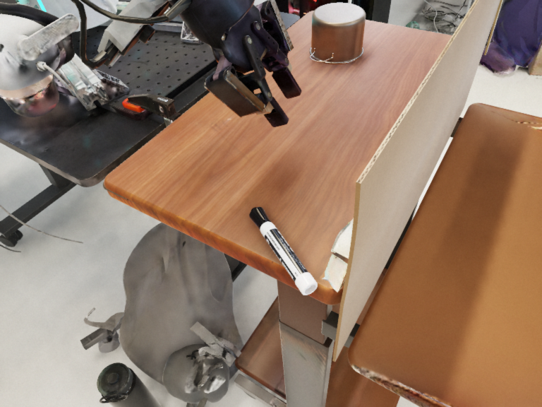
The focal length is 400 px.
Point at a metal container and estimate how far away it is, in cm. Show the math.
Location: (330, 23)
Edge pixels: (335, 64), (339, 2)
Size in the image = √((339 - 335)² + (64 - 2)²) = 62 px
True size ≈ 10.8 cm
Depth = focal length · true size / size in the image = 400 · 10.8 / 62 = 69.7 cm
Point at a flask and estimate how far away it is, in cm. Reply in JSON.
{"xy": [116, 391], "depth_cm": 85.8}
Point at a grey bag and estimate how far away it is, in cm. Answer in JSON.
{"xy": [190, 327], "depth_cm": 97.2}
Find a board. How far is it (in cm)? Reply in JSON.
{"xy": [401, 167], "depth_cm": 37.3}
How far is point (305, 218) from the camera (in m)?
0.464
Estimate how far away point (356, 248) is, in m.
0.325
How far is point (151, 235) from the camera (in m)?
1.002
